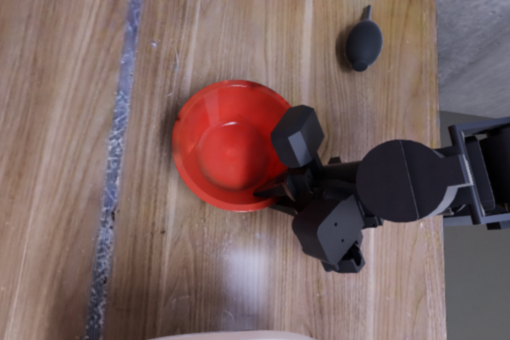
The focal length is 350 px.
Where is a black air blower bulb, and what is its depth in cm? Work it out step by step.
Position in the image: (367, 38)
Edges: (351, 29), (381, 50)
Size in the image = sqrt((381 - 351)**2 + (50 - 29)**2) = 37 px
Physical size ~ 5.4 cm
Depth = focal length * physical size / size in the image = 350 * 5.4 / 37 = 51.1 cm
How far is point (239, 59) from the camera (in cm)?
52.1
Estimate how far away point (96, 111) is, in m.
0.478
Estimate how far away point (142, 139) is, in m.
0.479
